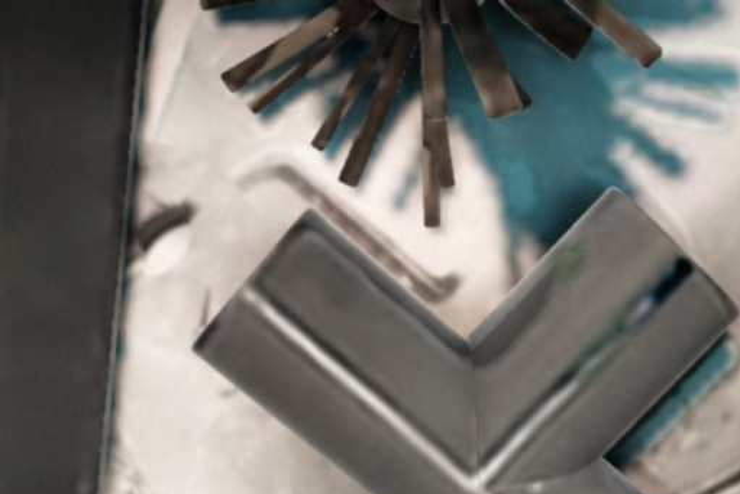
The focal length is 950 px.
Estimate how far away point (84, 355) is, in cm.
15.2
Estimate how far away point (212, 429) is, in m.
0.16
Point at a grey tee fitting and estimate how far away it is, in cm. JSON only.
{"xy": [549, 397], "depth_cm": 13.4}
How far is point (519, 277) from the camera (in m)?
0.16
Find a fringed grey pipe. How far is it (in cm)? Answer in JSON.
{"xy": [503, 93], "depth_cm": 10.5}
